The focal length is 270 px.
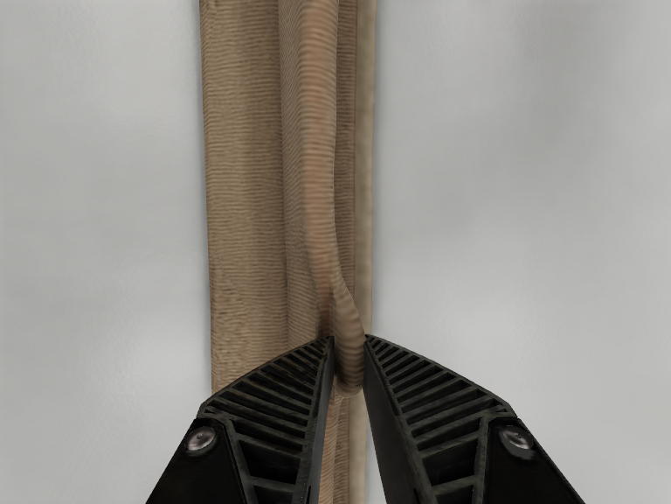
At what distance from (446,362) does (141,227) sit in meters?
0.191

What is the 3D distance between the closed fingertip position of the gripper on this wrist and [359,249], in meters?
0.059

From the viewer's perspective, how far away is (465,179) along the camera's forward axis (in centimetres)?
16.1

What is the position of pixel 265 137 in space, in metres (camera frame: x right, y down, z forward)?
(-0.034, -0.054, 0.129)

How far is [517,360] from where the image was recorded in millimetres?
174

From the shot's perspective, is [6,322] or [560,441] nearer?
[6,322]

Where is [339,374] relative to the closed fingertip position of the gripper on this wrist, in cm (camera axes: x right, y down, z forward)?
(-0.3, 0.5, -1.1)

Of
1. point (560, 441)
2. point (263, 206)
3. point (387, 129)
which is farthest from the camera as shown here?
point (560, 441)

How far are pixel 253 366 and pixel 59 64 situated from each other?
0.577ft

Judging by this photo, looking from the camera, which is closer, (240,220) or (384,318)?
(240,220)

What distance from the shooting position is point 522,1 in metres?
0.157

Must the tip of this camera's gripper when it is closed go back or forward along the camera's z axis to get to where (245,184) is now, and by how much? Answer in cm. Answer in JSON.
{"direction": "forward", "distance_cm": 2.7}

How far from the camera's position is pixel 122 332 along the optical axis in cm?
14.4

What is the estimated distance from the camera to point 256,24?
125mm

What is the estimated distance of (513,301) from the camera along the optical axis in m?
0.170

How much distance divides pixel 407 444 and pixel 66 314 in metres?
0.177

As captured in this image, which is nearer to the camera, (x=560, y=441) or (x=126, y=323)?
(x=126, y=323)

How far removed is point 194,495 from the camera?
0.044 meters

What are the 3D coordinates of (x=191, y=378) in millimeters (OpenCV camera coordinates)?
(-80, 70, 150)

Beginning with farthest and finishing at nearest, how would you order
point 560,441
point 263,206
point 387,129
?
point 560,441
point 387,129
point 263,206

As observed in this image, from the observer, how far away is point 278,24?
125 mm

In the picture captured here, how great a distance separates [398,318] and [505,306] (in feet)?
0.228

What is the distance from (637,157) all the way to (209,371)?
29.3cm

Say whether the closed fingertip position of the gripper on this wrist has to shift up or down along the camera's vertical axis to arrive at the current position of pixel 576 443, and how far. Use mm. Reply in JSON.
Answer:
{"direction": "down", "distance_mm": 92}

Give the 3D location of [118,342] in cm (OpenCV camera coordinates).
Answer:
(-11.6, 4.8, 14.4)

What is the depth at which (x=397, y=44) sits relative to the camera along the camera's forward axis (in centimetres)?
15.0

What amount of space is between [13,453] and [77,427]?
1.31 inches
